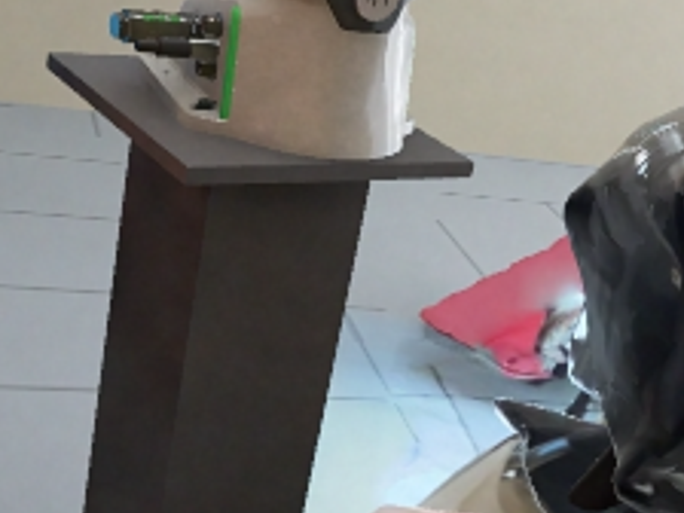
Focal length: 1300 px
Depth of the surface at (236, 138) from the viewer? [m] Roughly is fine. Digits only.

0.88

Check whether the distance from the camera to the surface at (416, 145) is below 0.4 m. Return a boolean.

false

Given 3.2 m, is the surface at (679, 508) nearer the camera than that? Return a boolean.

true

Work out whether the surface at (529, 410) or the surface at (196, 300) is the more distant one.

surface at (529, 410)

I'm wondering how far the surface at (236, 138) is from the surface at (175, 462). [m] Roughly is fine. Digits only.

0.25

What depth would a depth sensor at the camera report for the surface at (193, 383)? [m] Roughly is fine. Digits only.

0.95

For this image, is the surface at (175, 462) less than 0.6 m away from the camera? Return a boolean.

false

